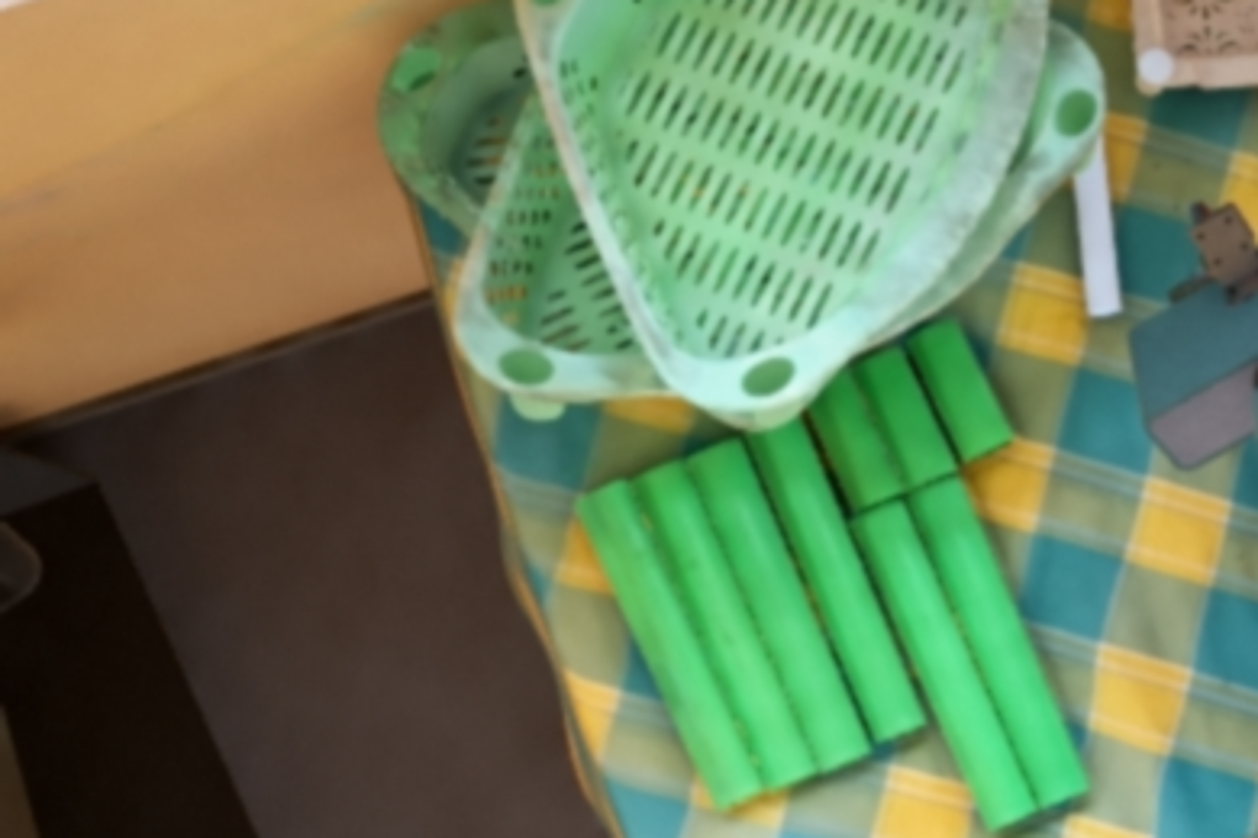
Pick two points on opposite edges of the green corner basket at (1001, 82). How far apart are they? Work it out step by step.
Real size ≈ 25.8 cm
Edges: (583, 212), (1048, 27)
Size in the image = √((1048 - 583)² + (212 - 27)²) = 500 px
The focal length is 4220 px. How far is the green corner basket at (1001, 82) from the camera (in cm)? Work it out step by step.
Depth = focal length × real size / size in the image = 4220 × 25.8 / 500 = 217.8 cm
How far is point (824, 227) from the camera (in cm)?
218.4
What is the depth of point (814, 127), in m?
2.204
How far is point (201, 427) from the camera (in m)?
2.916
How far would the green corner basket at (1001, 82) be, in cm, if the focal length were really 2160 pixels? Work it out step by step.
Depth = focal length × real size / size in the image = 2160 × 25.8 / 500 = 111.5 cm
